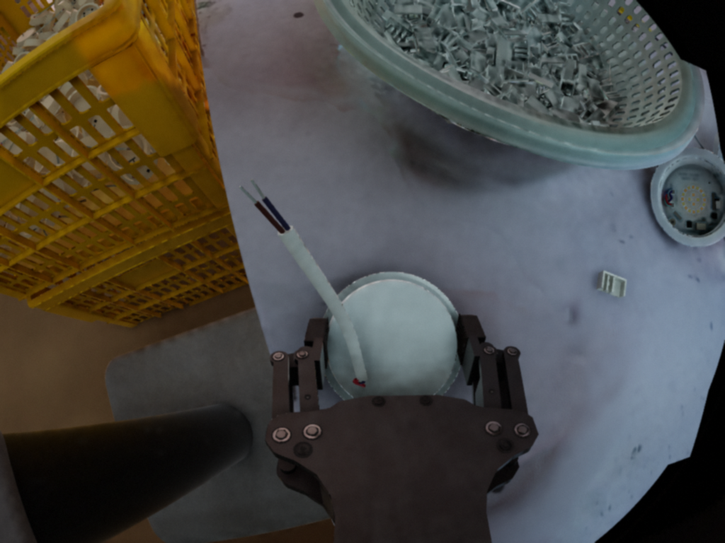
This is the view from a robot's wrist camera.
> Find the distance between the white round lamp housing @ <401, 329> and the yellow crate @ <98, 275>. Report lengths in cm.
Around 72.5 centimeters.
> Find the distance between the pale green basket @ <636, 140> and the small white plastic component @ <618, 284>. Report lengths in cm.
Around 10.9 centimeters.
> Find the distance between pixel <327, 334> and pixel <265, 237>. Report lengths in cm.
Around 8.4 centimeters.
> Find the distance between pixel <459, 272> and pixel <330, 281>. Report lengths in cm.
Around 7.5 centimeters.
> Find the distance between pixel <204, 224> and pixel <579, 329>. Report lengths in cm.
Around 61.7 centimeters.
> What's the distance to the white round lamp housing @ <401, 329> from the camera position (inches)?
Somewhere near 6.6 inches.
